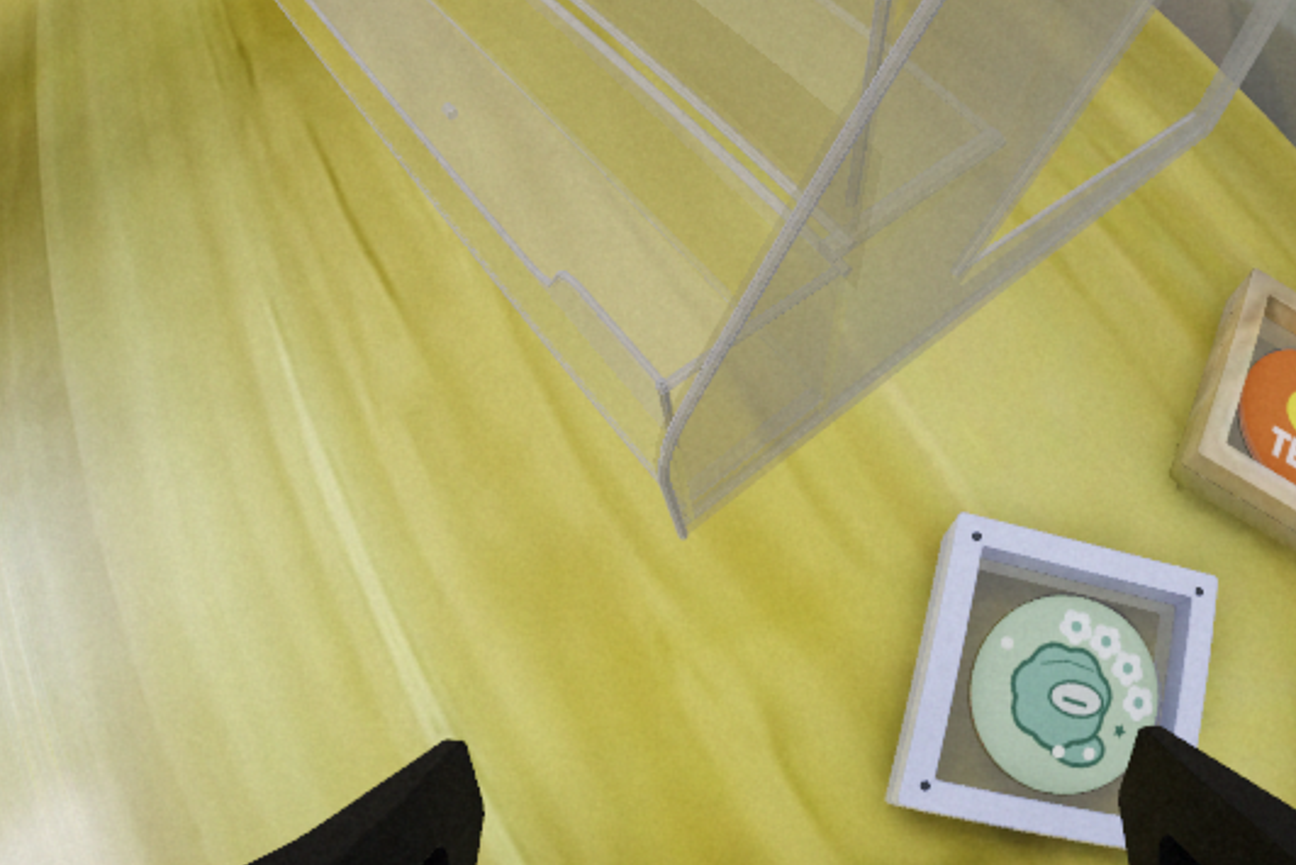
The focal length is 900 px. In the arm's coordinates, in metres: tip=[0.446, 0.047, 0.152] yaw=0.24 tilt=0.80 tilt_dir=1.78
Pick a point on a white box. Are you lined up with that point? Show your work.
White box: pixel (987, 695)
Where the gripper would land if lowered straight down: (778, 785)
Offset right in the picture ≈ 0.047 m
Offset up in the picture ≈ 0.019 m
Picture right, in the arm's axes = (cos(yaw), sin(yaw)) = (cos(0.24), sin(0.24)) = (0.971, 0.238)
Picture up, in the arm's axes = (-sin(yaw), cos(yaw)) = (-0.238, 0.971)
Move = offset right * picture right + offset up * picture up = 0.047 * (0.971, 0.238) + 0.019 * (-0.238, 0.971) = (0.041, 0.030) m
New position = tip + move = (0.446, 0.047) + (0.041, 0.030) = (0.487, 0.077) m
Distance to move = sqrt(0.041^2 + 0.030^2) = 0.051 m
Lined up (within 0.02 m)? 0.051 >= 0.02, so no
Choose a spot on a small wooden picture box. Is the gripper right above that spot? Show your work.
Small wooden picture box: pixel (1267, 388)
Where the gripper would land if lowered straight down: (778, 785)
Offset right in the picture ≈ 0.136 m
Offset up in the picture ≈ 0.100 m
Picture right, in the arm's axes = (cos(yaw), sin(yaw)) = (cos(0.24), sin(0.24)) = (0.971, 0.238)
Picture up, in the arm's axes = (-sin(yaw), cos(yaw)) = (-0.238, 0.971)
Move = offset right * picture right + offset up * picture up = 0.136 * (0.971, 0.238) + 0.100 * (-0.238, 0.971) = (0.108, 0.129) m
New position = tip + move = (0.446, 0.047) + (0.108, 0.129) = (0.554, 0.176) m
Distance to move = sqrt(0.108^2 + 0.129^2) = 0.168 m
Lined up (within 0.02 m)? 0.168 >= 0.02, so no
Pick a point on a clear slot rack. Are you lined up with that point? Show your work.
Clear slot rack: pixel (710, 91)
Where the gripper would land if lowered straight down: (778, 785)
Offset right in the picture ≈ -0.016 m
Offset up in the picture ≈ 0.123 m
Picture right, in the arm's axes = (cos(yaw), sin(yaw)) = (cos(0.24), sin(0.24)) = (0.971, 0.238)
Picture up, in the arm's axes = (-sin(yaw), cos(yaw)) = (-0.238, 0.971)
Move = offset right * picture right + offset up * picture up = -0.016 * (0.971, 0.238) + 0.123 * (-0.238, 0.971) = (-0.045, 0.116) m
New position = tip + move = (0.446, 0.047) + (-0.045, 0.116) = (0.401, 0.163) m
Distance to move = sqrt((-0.045)^2 + 0.116^2) = 0.124 m
Lined up (within 0.02 m)? 0.124 >= 0.02, so no
